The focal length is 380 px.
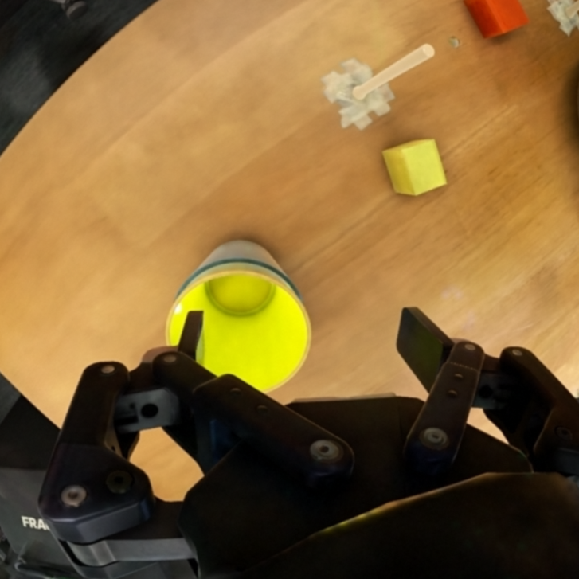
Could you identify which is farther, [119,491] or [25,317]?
[25,317]

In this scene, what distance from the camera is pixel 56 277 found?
272 millimetres

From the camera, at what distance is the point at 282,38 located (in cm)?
22.7

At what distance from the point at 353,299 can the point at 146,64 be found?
24.3 cm

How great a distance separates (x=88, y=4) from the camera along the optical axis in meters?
0.724

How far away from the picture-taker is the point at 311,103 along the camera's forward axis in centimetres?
24.8

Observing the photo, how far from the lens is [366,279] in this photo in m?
0.304

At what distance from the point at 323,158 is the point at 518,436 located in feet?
0.724

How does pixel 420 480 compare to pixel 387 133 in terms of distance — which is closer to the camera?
pixel 420 480

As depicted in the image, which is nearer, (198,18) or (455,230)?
(198,18)

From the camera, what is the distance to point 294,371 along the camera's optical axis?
20.6 centimetres

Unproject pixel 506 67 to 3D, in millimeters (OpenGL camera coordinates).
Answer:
(187, 186, -246)

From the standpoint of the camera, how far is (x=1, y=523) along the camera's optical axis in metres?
0.879

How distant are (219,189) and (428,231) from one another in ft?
0.555

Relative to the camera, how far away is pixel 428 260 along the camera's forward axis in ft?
0.995

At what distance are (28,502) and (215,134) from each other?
1.221m

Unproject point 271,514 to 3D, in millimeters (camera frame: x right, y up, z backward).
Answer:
(-3, -41, -61)
